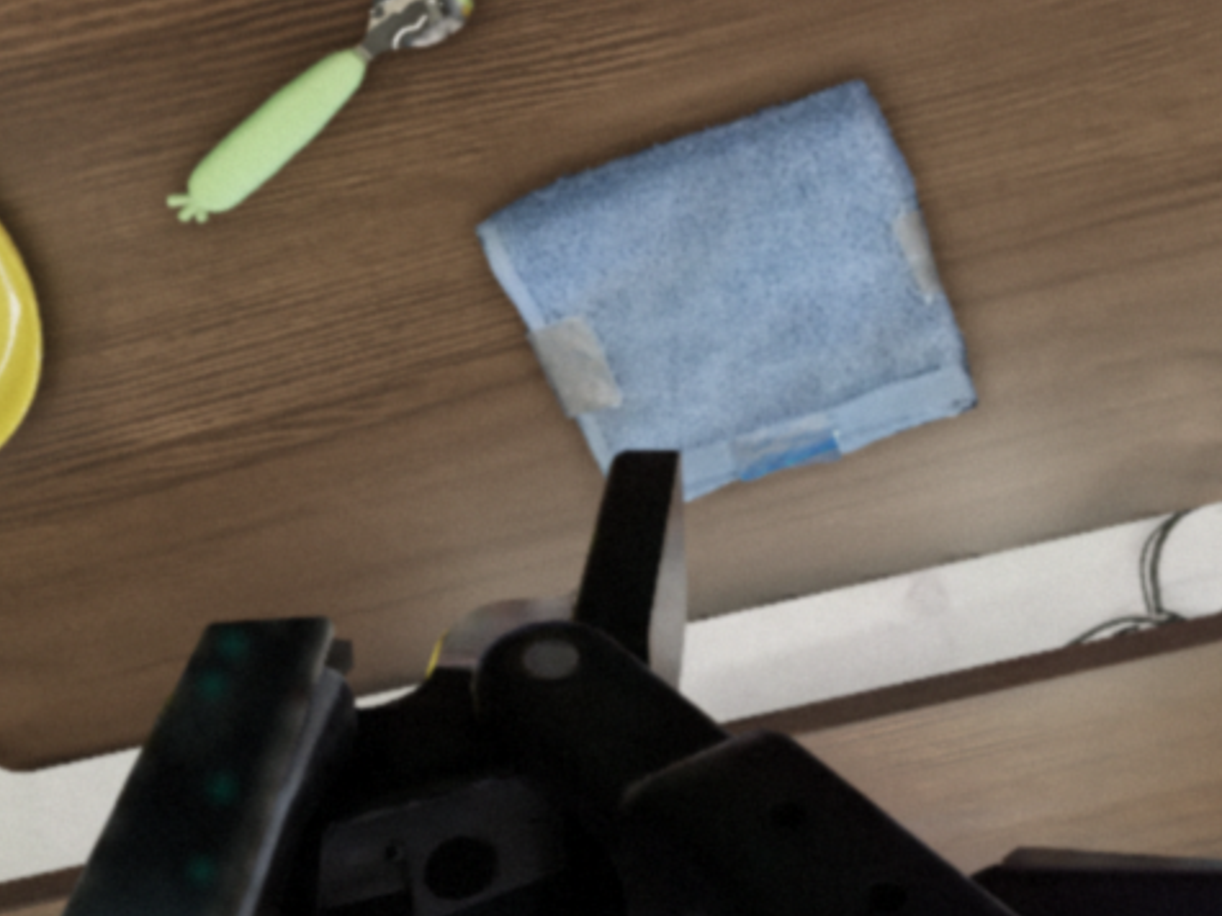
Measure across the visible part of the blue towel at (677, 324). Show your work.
True size ≈ 17.0 cm
Edge pixels: (542, 369), (928, 241)
Size in pixels = sqrt((928 - 542)^2 + (369 - 241)^2) = 407 px
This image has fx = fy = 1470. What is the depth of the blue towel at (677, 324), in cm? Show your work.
Depth = focal length * true size / size in pixels = 1470 * 17.0 / 407 = 61.4 cm
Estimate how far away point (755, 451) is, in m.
0.653
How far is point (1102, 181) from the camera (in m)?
0.601
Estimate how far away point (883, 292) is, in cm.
61.3
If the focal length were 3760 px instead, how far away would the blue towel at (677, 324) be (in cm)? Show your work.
Depth = focal length * true size / size in pixels = 3760 * 17.0 / 407 = 157.1 cm
